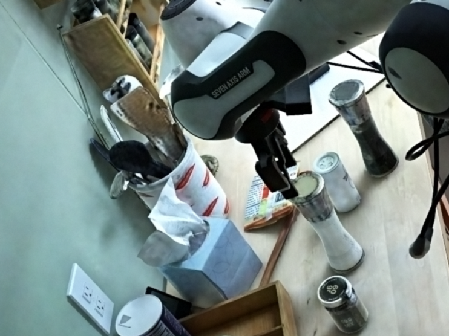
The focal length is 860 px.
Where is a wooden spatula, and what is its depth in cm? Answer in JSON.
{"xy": [148, 113], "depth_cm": 157.1}
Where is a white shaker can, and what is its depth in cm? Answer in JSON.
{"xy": [334, 174], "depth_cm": 148.7}
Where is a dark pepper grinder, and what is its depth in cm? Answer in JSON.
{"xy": [362, 129], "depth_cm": 150.4}
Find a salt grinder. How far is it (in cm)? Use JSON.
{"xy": [339, 255], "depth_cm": 142.9}
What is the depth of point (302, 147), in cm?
173.0
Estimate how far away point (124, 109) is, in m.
1.56
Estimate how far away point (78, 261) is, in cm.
138.5
